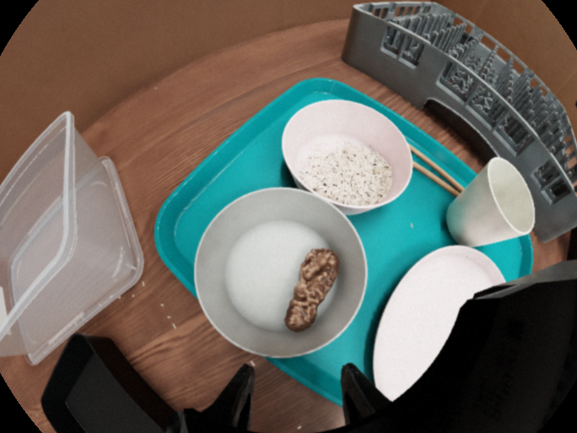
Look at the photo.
What is the two-direction offset between the gripper axis and the white rice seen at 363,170? Give it in mm.
Answer: 69 mm right, 86 mm up
The distance from the gripper fingertips to the grey dishwasher rack seen at 540,154 is what? Give it in mm.
Answer: 361 mm
how much do i slide the jaws over and up or down so they're lined up on the pale pink bowl seen at 323,129
Give it in mm.
Answer: 32 mm right, 129 mm up
How far back from the lens is the cream cup seen at 490,210? Give it in mm.
Answer: 137 mm
What forward distance along the gripper's pointing direction separates the fingertips from the pale pink bowl seen at 323,129? Give it in mm.
Answer: 178 mm
Quick one: lateral offset from the jaws to the clear plastic bin seen at 64,262? Give it in mm.
Answer: 150 mm left
Which way and how far, horizontally and vertically, to line the fingers up with the cream cup seen at 490,210? Give it in mm.
Answer: 162 mm right, 67 mm up
